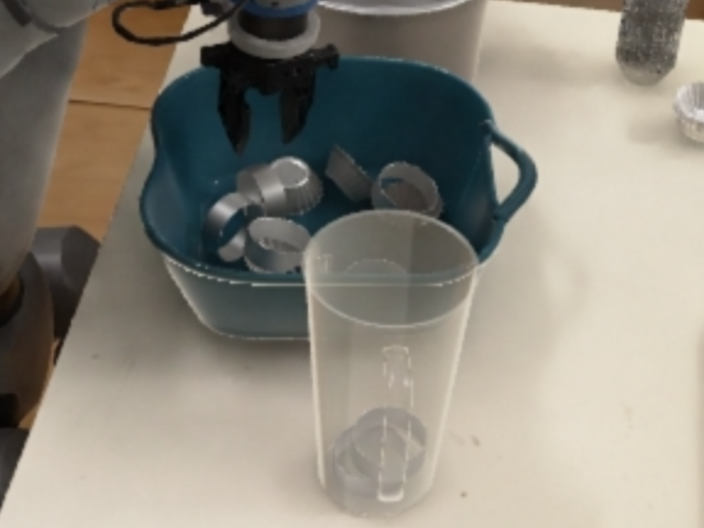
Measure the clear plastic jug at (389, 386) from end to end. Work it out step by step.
True span: about 19.1 cm
Opposite edges: (389, 210), (389, 515)
Span in pixels = 515 - 210 = 305 px
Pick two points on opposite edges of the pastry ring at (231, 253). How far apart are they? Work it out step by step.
True span: about 4.7 cm
Opposite edges: (215, 255), (244, 195)
Span in pixels = sqrt((244 - 215)^2 + (255 - 195)^2) = 67 px
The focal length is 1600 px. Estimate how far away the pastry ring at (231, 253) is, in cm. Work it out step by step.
Distance = focal length * true span / span in pixels = 1600 * 4.7 / 67 = 112.2 cm
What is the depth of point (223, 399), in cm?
106.0
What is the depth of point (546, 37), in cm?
145.2
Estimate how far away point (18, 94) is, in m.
1.001
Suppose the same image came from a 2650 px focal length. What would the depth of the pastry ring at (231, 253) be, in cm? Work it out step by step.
Distance = focal length * true span / span in pixels = 2650 * 4.7 / 67 = 185.9 cm
